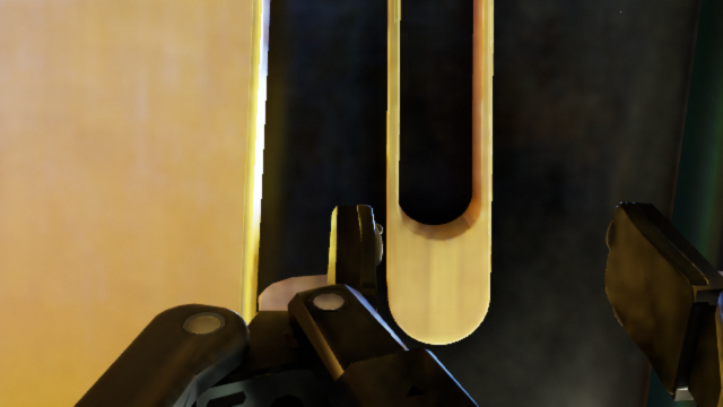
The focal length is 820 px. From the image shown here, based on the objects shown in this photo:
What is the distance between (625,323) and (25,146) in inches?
5.48

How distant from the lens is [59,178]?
0.193 m

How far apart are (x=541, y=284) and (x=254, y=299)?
7.5 centimetres

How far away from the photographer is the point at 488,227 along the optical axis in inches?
7.64

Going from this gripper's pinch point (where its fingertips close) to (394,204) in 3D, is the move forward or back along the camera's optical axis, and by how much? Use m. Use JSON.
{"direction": "forward", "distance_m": 0.025}

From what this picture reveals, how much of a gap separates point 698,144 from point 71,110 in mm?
158

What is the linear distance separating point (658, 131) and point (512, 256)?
0.049 metres

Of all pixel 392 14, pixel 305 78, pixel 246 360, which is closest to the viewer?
pixel 246 360

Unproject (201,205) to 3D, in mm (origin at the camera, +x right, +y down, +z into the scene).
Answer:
(-38, 0, 194)

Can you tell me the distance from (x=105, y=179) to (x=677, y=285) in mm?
128

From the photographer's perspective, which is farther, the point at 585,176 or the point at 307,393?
the point at 585,176

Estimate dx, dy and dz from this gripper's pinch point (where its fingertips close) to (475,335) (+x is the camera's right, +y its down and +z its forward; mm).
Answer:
(3, 27, 50)

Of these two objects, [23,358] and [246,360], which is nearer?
[246,360]

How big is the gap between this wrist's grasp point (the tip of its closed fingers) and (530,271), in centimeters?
5.1

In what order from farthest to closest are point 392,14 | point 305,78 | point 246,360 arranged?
point 305,78, point 392,14, point 246,360

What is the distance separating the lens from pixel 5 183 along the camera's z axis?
0.635 ft

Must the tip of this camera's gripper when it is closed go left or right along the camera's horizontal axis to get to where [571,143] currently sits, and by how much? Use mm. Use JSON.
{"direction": "right", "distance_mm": 27}

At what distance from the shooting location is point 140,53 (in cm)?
18.8

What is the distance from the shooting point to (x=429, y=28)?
0.205 m

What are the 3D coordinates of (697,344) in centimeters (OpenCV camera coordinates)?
(5.4, 2.3, 13.2)

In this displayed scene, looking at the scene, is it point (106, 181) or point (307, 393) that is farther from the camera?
point (106, 181)

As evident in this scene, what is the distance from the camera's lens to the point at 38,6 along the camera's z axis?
0.612 ft

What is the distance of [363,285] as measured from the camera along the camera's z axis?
12.9 centimetres

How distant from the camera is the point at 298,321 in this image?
0.380 ft

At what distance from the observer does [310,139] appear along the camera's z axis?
0.210 meters

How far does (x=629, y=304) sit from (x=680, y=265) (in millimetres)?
23

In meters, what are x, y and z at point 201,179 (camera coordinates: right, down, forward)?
(-0.038, -0.006, 0.193)
